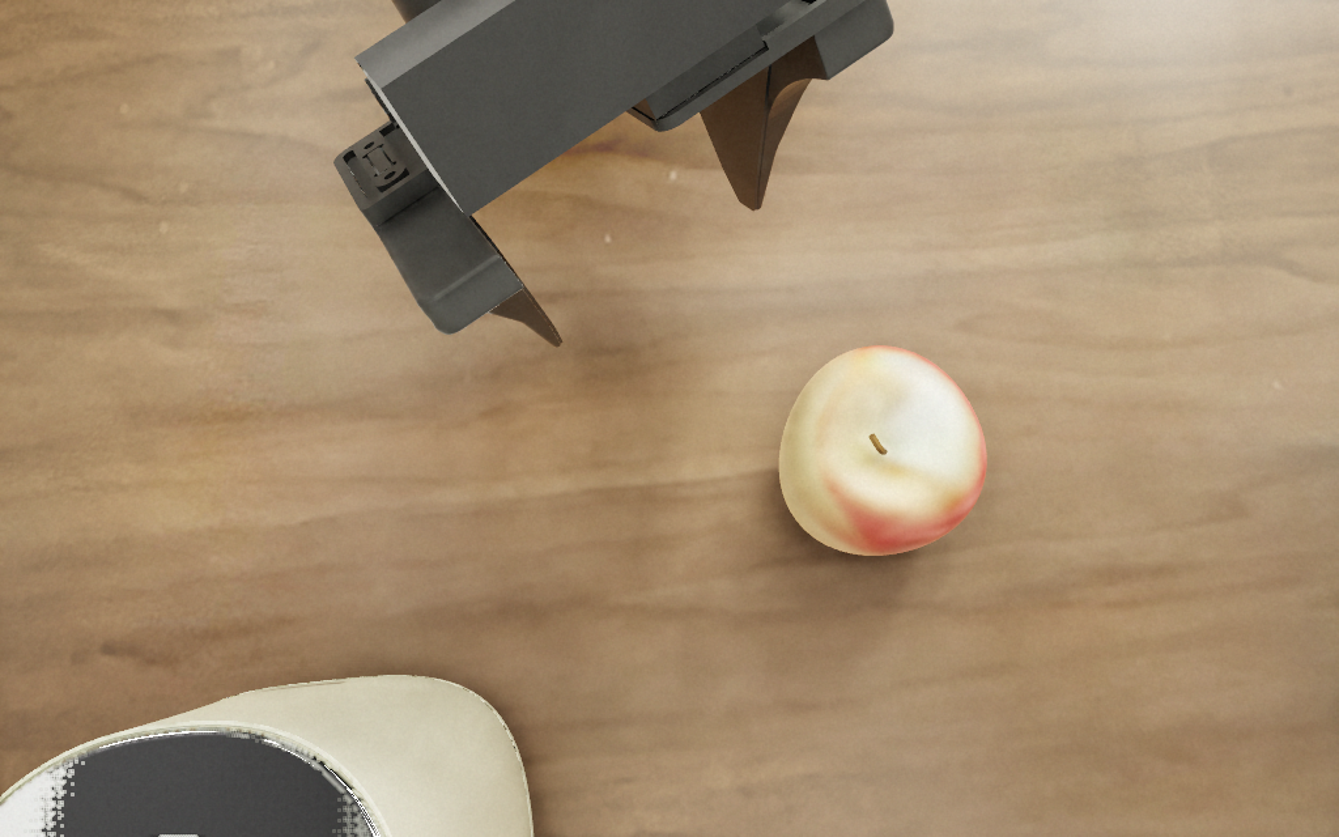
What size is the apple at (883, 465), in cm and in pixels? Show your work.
Physical size: about 6.6 cm
Opposite edges: (883, 345), (883, 555)
Size in the image = 555 - 345 = 210 px
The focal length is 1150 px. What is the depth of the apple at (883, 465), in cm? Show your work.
Depth = focal length * physical size / size in the image = 1150 * 6.6 / 210 = 36.1 cm
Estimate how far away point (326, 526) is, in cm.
41.4
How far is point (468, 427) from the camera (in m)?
0.42
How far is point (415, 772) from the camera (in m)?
0.31
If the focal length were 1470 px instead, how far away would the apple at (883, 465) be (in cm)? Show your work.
Depth = focal length * physical size / size in the image = 1470 * 6.6 / 210 = 46.2 cm
